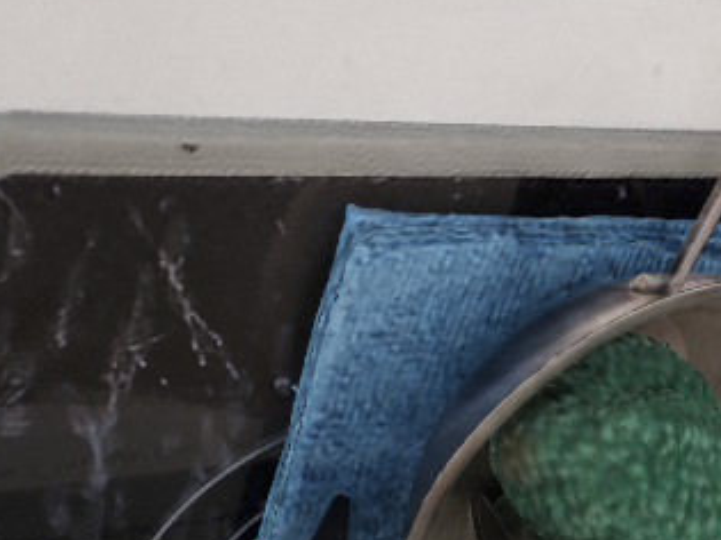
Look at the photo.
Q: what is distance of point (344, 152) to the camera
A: 18.4 centimeters
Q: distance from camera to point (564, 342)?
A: 17.9 centimeters
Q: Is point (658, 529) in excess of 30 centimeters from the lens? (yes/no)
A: no
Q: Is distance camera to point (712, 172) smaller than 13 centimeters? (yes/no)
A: no
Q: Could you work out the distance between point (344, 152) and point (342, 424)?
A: 5.2 centimeters
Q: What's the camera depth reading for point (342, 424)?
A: 20.7 centimeters
